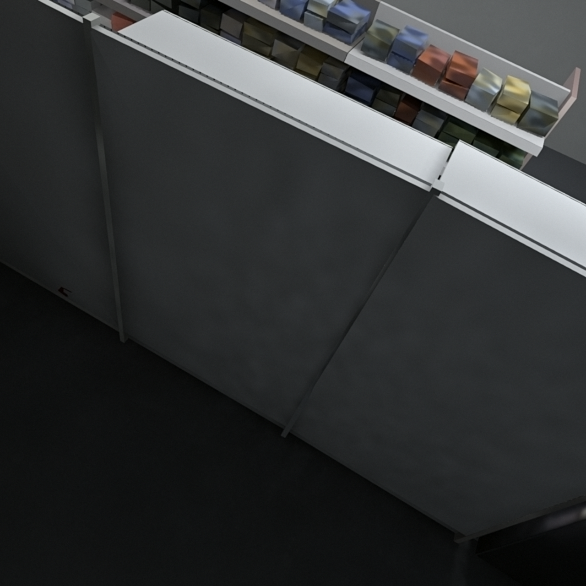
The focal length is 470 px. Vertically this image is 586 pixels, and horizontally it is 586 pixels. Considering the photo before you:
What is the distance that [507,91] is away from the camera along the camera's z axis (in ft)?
8.419

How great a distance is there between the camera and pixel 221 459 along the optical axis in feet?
9.082

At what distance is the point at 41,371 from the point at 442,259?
2.436 metres

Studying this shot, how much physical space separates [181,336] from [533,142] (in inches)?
86.93

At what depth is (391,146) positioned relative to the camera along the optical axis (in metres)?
1.597

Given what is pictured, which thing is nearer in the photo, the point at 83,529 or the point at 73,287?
the point at 83,529

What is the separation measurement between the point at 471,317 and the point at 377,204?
0.513 metres

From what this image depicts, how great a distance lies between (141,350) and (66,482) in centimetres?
86.2

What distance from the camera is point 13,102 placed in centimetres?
190.3

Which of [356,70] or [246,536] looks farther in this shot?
[356,70]

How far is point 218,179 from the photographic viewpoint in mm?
1699

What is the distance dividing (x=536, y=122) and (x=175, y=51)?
197.1 centimetres

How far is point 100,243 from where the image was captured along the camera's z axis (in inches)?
92.39

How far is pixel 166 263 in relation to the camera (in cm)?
220.8

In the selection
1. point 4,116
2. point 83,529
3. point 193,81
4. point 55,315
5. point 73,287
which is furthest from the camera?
point 55,315

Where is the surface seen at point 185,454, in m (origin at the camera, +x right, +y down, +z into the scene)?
(-0.622, 0.931, 2.738)

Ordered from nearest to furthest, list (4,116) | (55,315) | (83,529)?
(4,116) < (83,529) < (55,315)

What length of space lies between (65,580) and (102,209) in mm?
1763

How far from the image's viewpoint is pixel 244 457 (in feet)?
9.216

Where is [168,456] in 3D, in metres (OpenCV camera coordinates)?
(-0.712, 0.934, 2.708)

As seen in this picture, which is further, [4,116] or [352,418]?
[352,418]

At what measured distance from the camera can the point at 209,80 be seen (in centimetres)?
146.3

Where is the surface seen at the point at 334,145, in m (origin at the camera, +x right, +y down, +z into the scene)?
(0.124, -0.441, 1.417)
